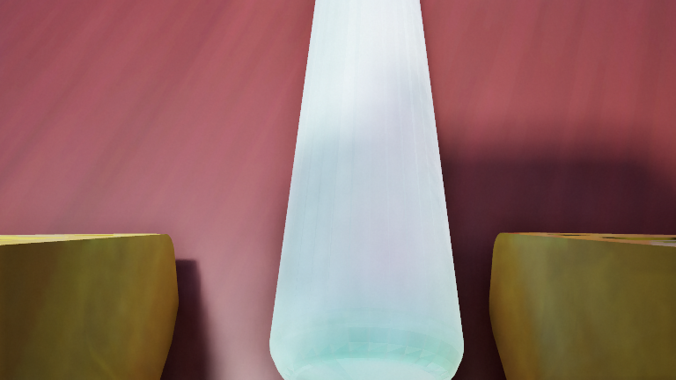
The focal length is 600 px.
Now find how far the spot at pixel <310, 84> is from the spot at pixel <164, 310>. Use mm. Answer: 39 millimeters
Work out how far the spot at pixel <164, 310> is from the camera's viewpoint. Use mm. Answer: 86 millimeters
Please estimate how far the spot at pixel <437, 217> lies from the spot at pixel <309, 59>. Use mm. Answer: 35 millimeters
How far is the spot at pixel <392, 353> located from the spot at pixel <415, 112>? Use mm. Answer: 34 millimeters
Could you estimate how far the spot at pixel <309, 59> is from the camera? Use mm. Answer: 93 millimeters
